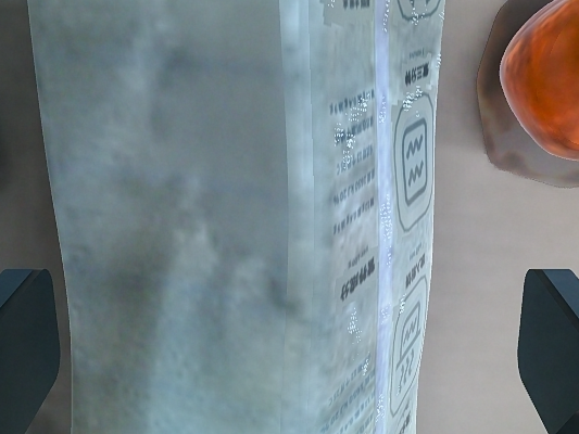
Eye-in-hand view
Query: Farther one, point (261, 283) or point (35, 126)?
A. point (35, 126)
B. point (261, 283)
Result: A
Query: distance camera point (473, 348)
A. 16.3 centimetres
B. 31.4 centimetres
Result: B
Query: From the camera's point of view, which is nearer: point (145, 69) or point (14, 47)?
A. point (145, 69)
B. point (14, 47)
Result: A
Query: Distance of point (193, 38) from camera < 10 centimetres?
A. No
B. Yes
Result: A
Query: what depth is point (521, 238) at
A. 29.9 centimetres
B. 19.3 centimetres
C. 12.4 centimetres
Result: A
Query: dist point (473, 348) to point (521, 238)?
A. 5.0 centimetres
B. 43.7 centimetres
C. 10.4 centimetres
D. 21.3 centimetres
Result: A
